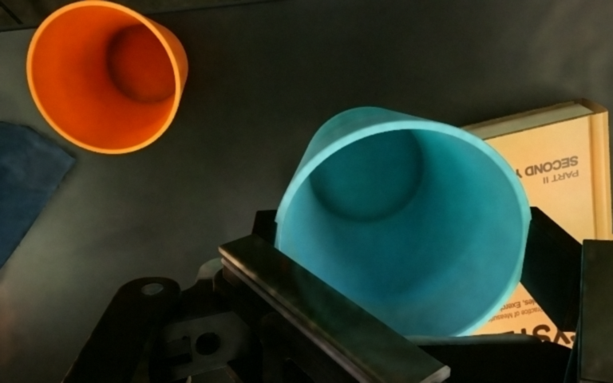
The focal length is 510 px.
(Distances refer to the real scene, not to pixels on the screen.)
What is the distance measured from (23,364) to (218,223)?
21.1cm

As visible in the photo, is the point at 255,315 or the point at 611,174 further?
the point at 611,174

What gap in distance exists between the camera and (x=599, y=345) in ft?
0.256

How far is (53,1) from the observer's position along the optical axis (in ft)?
3.305

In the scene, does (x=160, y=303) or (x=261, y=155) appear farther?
(x=261, y=155)

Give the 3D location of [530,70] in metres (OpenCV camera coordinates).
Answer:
(0.155, -0.084, 0.353)

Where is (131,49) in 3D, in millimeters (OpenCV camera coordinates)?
(-116, -94, 338)

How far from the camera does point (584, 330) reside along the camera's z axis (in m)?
0.082

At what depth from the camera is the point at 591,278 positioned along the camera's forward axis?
3.92 inches

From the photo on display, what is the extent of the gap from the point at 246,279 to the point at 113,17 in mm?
245

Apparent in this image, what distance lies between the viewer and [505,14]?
13.39 inches

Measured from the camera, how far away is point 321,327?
85 millimetres

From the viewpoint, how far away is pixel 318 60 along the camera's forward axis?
0.347m

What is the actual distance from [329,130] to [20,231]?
1.005 feet

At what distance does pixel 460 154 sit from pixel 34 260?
348 mm

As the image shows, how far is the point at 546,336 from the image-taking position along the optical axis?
377mm

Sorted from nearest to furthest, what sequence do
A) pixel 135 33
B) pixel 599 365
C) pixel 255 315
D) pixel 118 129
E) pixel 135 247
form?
pixel 599 365, pixel 255 315, pixel 118 129, pixel 135 33, pixel 135 247

